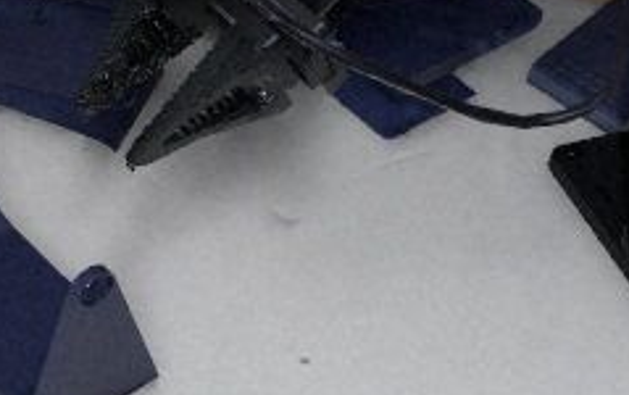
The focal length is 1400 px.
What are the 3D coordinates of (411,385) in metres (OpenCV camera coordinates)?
(0.050, 0.097, 0.717)

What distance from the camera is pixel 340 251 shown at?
77.7cm

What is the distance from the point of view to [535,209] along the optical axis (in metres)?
0.82

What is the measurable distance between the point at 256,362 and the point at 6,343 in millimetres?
122

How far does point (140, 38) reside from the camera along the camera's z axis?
25.37 inches

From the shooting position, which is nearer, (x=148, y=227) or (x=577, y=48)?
(x=148, y=227)

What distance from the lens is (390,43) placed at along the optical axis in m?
0.87

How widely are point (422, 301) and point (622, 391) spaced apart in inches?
4.64

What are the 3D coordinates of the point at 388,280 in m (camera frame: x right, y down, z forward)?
(0.040, 0.045, 0.766)

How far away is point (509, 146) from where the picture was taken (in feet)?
2.81

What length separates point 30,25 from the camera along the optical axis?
844 mm

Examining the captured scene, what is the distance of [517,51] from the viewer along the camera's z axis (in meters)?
0.92

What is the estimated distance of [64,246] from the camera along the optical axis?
0.76 meters

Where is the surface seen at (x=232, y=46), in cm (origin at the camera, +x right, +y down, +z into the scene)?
(-3.5, -6.5, 61.3)

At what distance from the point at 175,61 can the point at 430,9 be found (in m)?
0.17

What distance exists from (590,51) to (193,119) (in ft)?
1.17

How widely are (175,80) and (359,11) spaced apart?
0.410 ft

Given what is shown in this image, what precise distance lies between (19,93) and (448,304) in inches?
10.65

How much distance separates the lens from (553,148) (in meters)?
0.84

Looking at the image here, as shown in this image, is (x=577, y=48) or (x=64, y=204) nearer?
(x=64, y=204)
